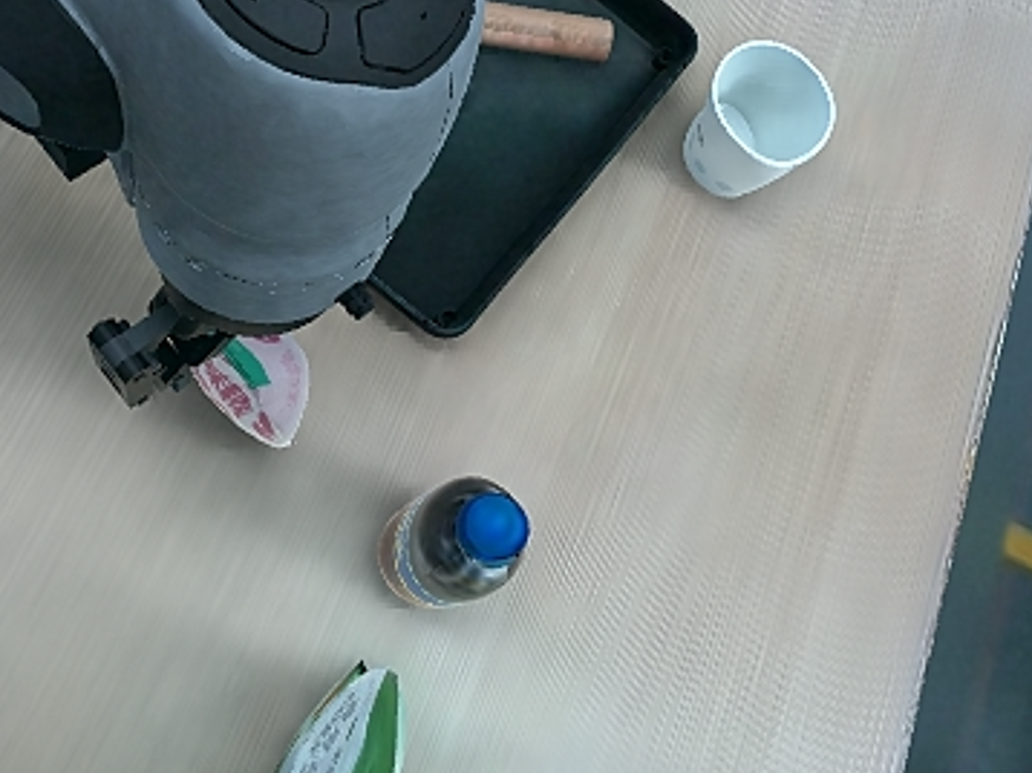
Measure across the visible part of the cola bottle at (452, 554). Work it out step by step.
Actual size ≈ 5.9 cm
Opposite edges: (432, 487), (466, 602)
Size in pixels = √((466 - 432)² + (602 - 487)²) = 120 px
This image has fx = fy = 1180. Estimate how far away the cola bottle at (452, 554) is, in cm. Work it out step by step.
Depth = focal length · actual size / size in pixels = 1180 · 5.9 / 120 = 58.0 cm
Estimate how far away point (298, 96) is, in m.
0.253
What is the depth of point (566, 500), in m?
0.707
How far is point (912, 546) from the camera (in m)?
0.755
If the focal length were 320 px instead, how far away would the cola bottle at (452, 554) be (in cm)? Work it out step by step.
Depth = focal length · actual size / size in pixels = 320 · 5.9 / 120 = 15.7 cm
